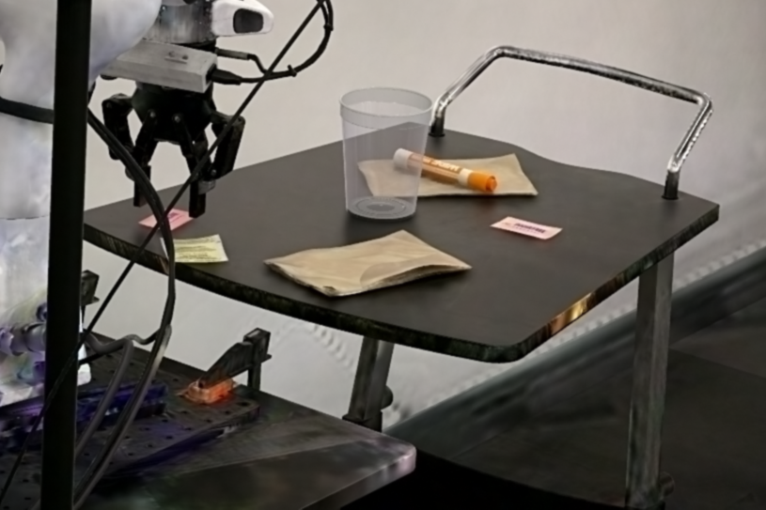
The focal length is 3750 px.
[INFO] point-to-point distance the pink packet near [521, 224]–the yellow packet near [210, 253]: 0.3 meters
